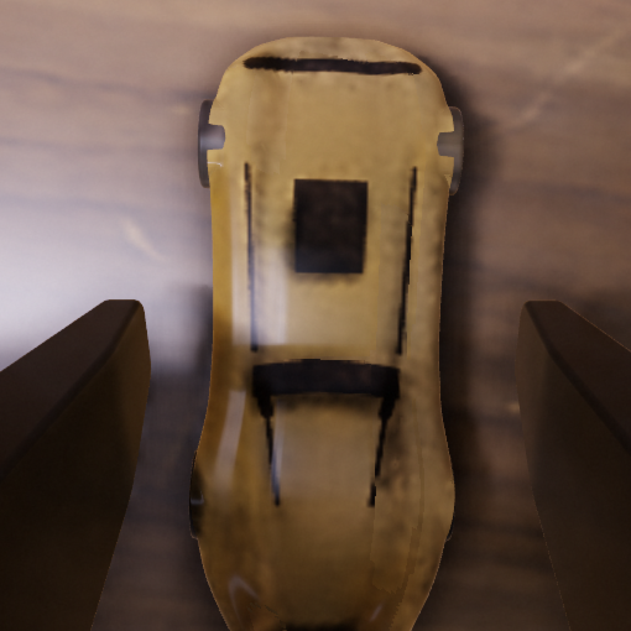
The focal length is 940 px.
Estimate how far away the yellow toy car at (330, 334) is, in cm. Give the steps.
True size ≈ 2.7 cm
Opposite edges: (213, 332), (439, 337)
Apparent size = √((439 − 213)² + (337 − 332)²) = 226 px
Depth = focal length × true size / apparent size = 940 × 2.7 / 226 = 11.2 cm
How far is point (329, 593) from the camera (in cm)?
10.9
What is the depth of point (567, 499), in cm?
8.9
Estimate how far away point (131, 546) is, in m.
0.121
